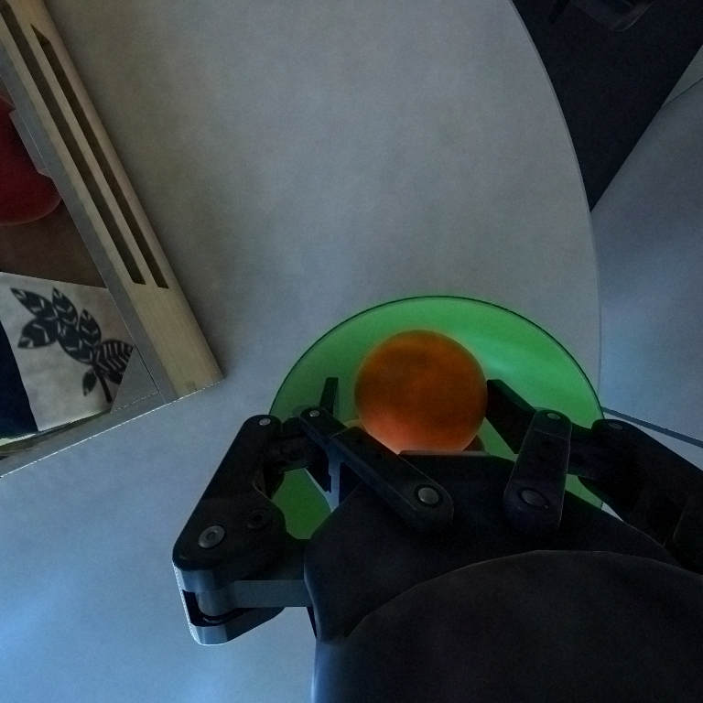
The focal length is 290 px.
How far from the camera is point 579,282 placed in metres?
0.198

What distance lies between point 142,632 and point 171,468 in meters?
0.149

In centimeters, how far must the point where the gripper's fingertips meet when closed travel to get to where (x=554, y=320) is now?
12.1

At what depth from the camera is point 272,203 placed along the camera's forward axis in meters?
0.198

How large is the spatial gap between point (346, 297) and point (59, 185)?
16.5 centimetres

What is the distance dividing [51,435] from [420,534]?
0.869 feet

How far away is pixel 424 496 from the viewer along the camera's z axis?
0.069 m

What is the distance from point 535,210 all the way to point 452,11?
13.6cm

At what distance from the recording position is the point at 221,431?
0.217 metres

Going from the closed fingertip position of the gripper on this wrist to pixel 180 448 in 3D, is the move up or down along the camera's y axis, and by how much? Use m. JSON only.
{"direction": "down", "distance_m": 0.054}

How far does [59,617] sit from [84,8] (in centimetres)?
45.6

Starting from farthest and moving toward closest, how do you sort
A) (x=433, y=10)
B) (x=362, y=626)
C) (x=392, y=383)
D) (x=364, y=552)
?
(x=433, y=10) → (x=392, y=383) → (x=364, y=552) → (x=362, y=626)

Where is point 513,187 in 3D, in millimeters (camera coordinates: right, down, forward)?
(110, -111, 192)

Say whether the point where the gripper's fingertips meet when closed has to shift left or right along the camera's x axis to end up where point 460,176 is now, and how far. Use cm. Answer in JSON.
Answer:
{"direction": "right", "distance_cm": 4.0}

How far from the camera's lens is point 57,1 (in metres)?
0.188

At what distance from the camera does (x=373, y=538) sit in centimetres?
6.6

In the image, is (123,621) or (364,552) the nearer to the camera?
(364,552)

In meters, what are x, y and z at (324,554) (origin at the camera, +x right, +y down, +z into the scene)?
(-0.006, 0.045, 0.063)

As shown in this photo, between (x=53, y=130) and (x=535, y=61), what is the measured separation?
0.941ft

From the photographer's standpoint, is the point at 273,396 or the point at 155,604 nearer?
the point at 273,396

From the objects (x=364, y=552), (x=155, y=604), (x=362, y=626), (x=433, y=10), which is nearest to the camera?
(x=362, y=626)

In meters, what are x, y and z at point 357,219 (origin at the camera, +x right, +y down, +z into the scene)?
(0.004, -0.092, 0.197)

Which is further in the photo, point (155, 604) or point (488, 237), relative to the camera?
point (155, 604)

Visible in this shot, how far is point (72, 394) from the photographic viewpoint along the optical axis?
14.7 cm

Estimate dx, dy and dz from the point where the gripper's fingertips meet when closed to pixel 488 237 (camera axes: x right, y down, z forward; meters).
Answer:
(0.060, -0.099, 0.026)

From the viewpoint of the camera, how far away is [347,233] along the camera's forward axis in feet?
0.652

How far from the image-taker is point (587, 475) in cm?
10.8
